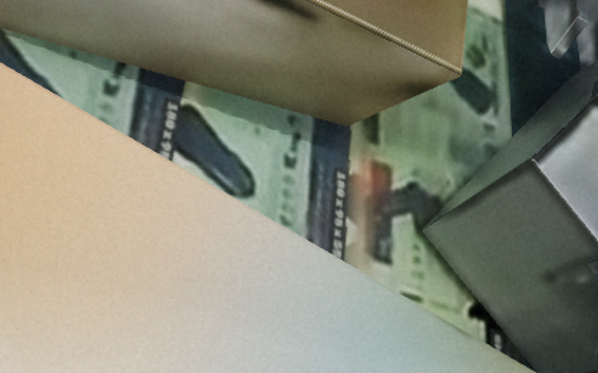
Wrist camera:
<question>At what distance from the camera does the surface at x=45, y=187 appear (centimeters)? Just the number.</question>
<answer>22.6</answer>
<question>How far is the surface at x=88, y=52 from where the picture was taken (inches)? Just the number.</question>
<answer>13.7</answer>
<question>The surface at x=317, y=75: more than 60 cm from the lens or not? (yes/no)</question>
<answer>No.</answer>
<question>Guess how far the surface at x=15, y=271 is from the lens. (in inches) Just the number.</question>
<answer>8.3</answer>
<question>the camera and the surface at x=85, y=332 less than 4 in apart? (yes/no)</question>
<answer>No.</answer>
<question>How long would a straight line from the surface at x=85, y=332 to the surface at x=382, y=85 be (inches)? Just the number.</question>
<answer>7.5</answer>
